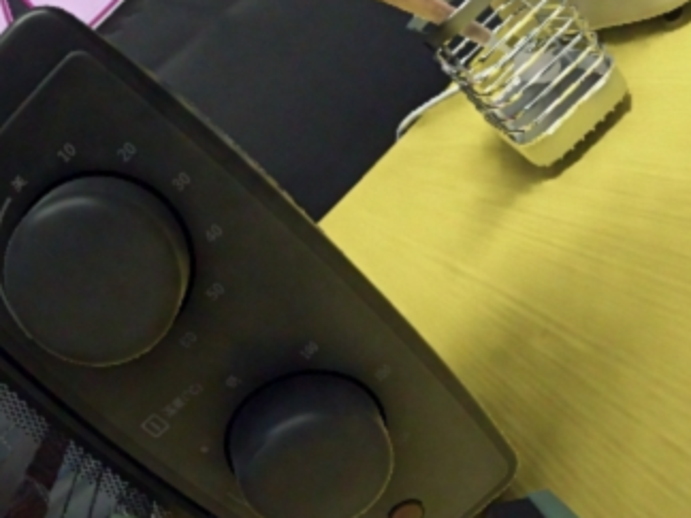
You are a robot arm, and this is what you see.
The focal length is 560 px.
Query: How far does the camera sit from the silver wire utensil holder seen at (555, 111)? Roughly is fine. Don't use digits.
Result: thirteen inches
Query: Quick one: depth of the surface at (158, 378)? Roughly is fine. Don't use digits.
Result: five inches
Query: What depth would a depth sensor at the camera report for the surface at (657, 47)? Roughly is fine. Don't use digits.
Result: eleven inches
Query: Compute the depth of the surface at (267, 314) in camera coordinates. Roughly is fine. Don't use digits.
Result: five inches
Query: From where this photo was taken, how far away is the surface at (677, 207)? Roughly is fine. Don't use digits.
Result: eight inches
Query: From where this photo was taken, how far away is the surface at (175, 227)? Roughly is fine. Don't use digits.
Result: four inches
